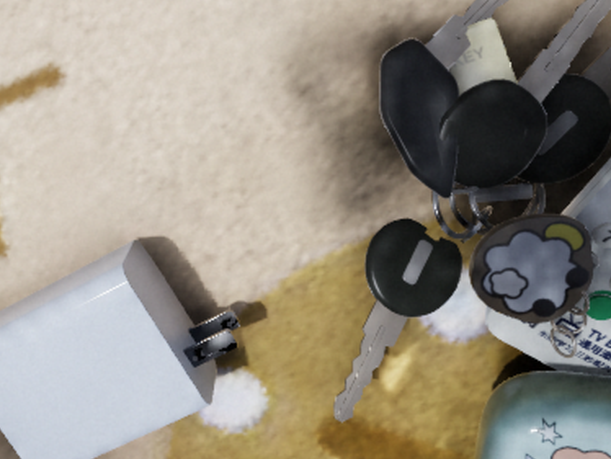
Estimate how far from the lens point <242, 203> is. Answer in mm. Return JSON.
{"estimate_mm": 229}
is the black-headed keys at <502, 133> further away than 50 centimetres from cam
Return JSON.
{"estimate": false}
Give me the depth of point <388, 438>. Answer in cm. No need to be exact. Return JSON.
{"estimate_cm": 26}
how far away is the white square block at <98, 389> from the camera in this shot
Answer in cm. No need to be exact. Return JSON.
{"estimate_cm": 22}
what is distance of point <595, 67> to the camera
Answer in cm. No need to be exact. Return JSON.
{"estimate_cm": 22}
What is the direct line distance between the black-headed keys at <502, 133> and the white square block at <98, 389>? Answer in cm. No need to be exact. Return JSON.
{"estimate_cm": 14}
